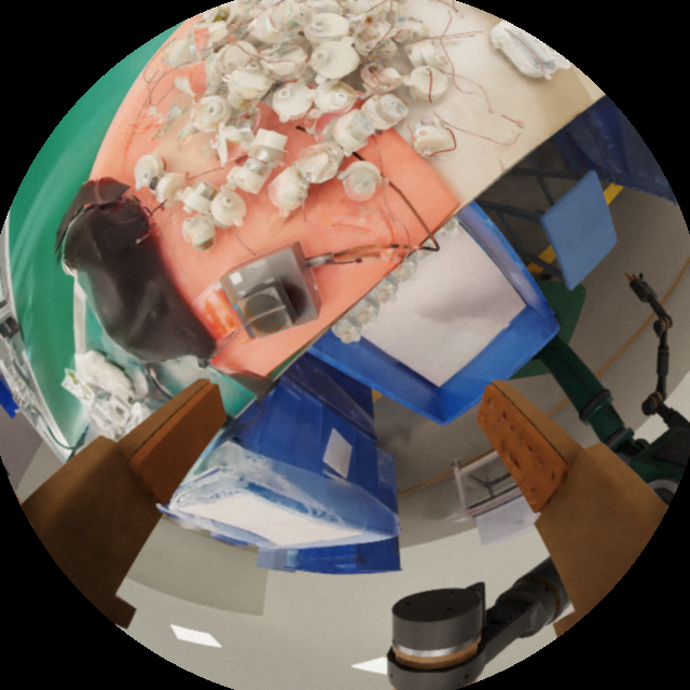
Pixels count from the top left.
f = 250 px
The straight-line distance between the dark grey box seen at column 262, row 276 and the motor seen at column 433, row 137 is 0.184 m.
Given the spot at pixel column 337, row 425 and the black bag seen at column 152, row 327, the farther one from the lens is the spot at pixel column 337, row 425.
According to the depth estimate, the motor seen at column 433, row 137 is 0.137 m from the camera.
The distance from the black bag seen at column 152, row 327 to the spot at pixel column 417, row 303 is 0.522 m.
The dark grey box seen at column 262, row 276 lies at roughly 0.200 m from the camera.
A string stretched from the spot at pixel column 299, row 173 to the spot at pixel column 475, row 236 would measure 0.472 m.
